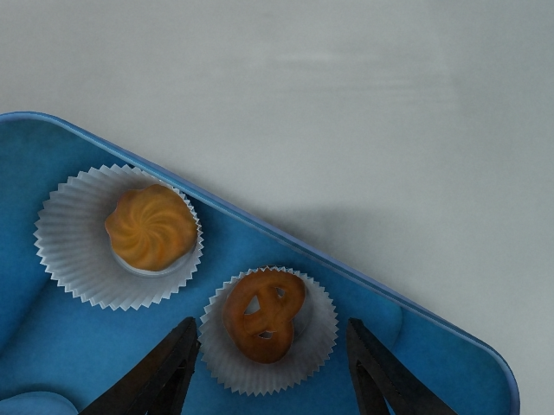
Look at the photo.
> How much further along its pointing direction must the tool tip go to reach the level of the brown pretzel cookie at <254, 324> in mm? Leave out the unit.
9
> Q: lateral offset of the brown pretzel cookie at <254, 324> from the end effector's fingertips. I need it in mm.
left by 9
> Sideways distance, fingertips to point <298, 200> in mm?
right by 15
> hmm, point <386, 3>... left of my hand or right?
right
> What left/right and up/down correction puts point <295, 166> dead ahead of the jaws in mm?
right by 13; up by 58
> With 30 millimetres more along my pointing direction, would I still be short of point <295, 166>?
yes
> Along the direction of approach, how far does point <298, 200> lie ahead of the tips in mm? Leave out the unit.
50
